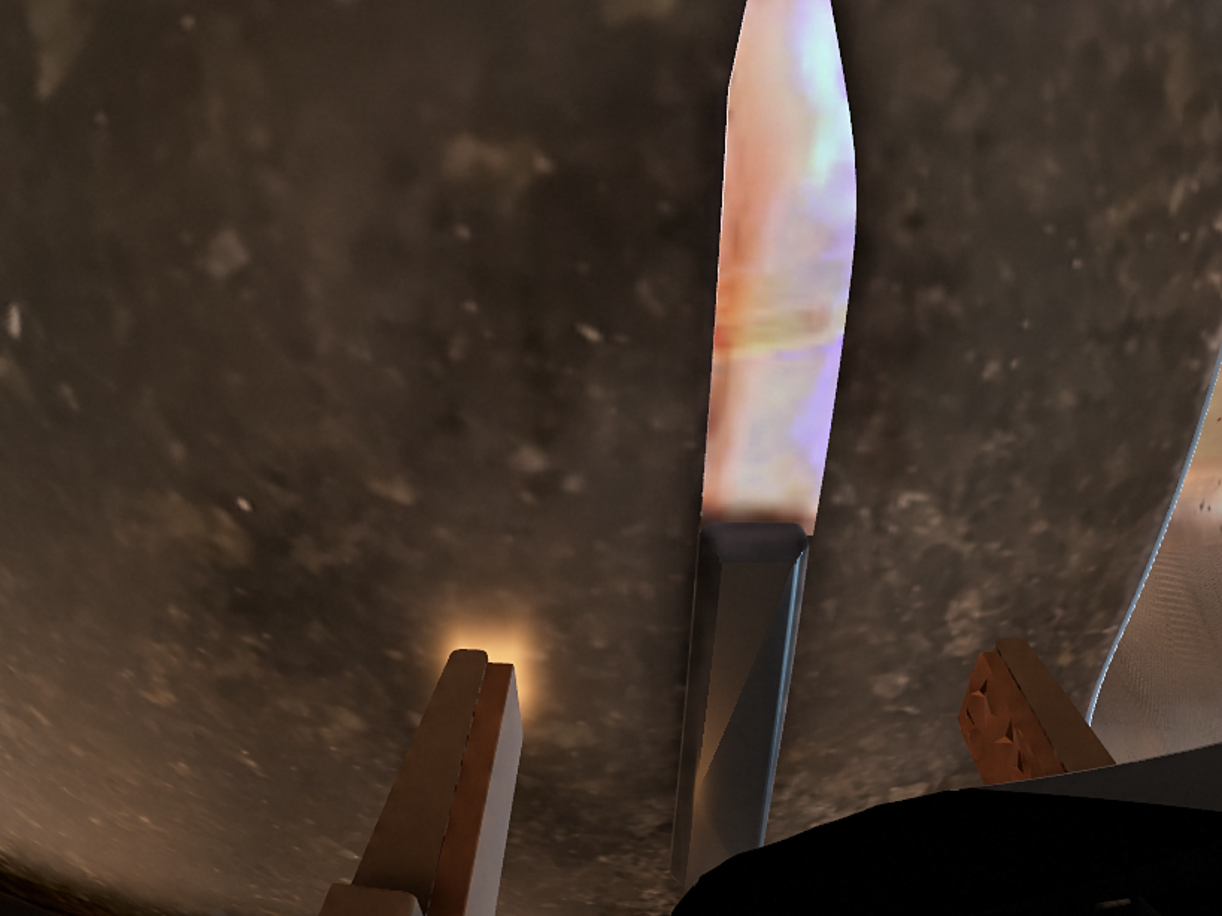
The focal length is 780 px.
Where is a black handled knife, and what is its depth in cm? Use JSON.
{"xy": [809, 240], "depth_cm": 8.0}
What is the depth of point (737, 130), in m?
0.075
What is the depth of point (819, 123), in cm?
7.4
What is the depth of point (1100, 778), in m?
0.014
